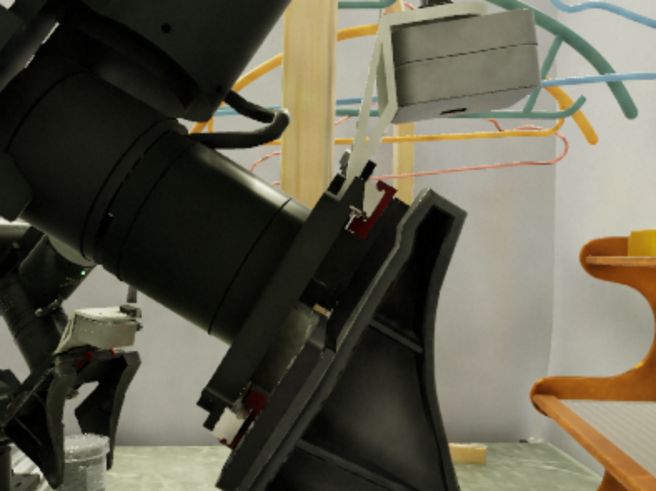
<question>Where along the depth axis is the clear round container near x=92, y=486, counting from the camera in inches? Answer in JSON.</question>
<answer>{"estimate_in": 24.2}</answer>
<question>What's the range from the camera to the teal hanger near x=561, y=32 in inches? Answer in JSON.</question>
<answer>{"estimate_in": 19.9}</answer>
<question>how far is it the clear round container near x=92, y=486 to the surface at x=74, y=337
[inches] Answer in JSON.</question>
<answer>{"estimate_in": 6.0}</answer>
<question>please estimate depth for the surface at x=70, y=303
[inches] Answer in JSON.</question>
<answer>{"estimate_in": 39.8}</answer>
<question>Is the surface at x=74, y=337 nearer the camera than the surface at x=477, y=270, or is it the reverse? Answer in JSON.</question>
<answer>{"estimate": "surface at x=74, y=337"}</answer>
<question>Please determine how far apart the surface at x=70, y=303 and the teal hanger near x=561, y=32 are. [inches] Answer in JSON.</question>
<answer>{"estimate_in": 31.4}</answer>
